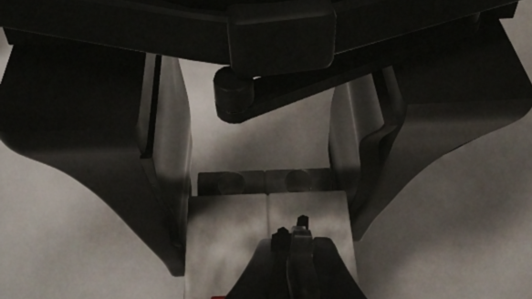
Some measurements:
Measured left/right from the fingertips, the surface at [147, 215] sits 2.7 cm left.
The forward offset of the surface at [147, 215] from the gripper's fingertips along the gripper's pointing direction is 1.2 cm.
